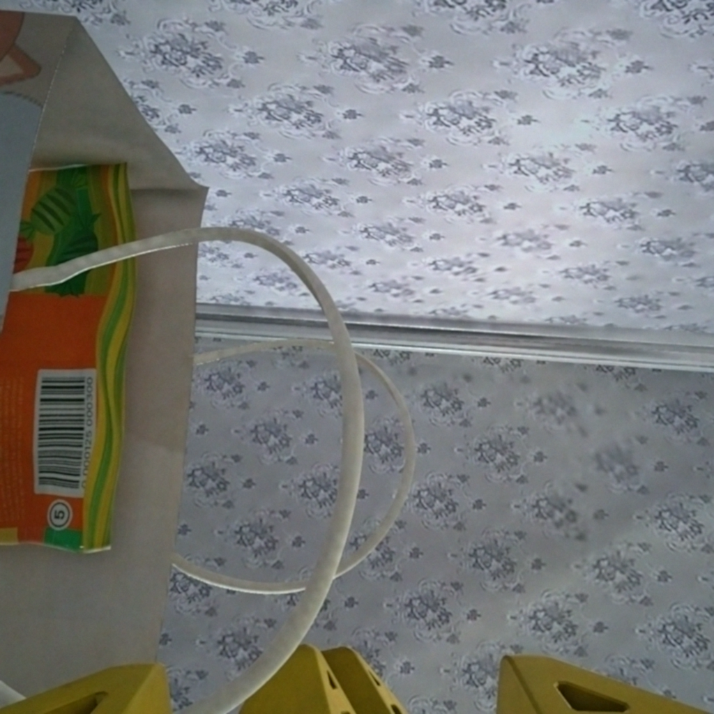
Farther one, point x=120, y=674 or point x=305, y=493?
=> Point x=305, y=493
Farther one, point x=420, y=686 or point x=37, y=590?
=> Point x=420, y=686
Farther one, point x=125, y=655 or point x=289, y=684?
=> Point x=125, y=655
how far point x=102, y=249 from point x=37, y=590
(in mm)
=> 124 millimetres
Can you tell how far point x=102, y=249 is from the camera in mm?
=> 269 millimetres
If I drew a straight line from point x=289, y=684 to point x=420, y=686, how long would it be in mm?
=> 653 millimetres
